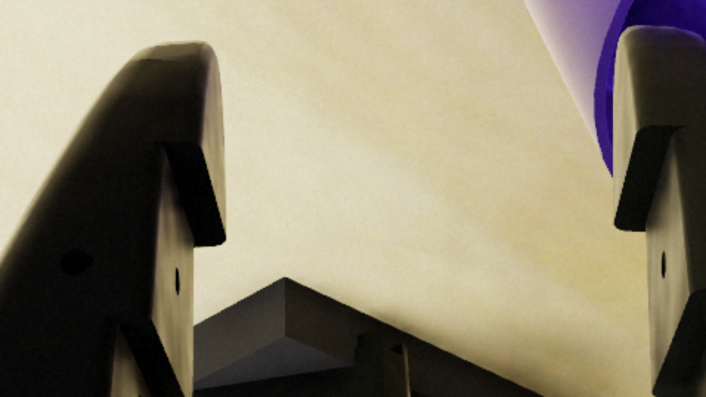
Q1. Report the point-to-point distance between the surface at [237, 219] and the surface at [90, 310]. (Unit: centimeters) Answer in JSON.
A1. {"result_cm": 13.3}

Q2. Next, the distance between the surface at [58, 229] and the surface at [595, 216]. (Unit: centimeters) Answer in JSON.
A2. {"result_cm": 14.4}

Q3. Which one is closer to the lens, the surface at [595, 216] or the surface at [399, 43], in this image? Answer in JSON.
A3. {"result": "surface at [399, 43]"}

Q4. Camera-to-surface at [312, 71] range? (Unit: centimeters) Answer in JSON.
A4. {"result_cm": 16.6}

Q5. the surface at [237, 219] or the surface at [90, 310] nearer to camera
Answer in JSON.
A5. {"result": "surface at [90, 310]"}

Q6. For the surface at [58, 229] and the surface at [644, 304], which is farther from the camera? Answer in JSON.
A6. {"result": "surface at [644, 304]"}

